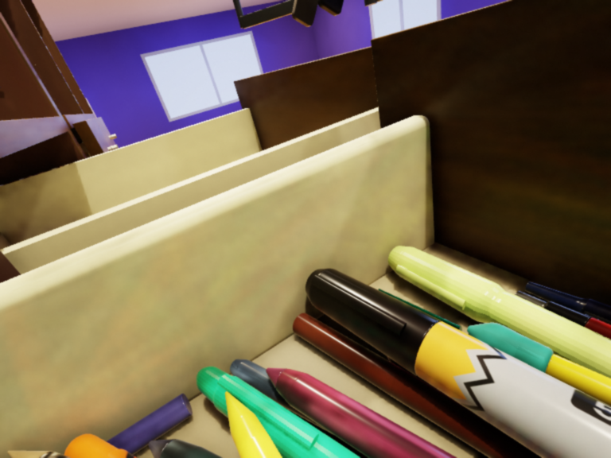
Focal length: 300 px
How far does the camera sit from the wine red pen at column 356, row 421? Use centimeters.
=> Somewhere near 8.6 centimetres.
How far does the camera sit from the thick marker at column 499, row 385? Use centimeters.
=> Somewhere near 7.8 centimetres.
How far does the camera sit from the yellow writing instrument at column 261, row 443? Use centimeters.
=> Somewhere near 7.1 centimetres.
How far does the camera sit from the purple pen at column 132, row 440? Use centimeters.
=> Somewhere near 10.9 centimetres.
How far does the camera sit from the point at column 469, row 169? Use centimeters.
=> Somewhere near 14.1 centimetres.
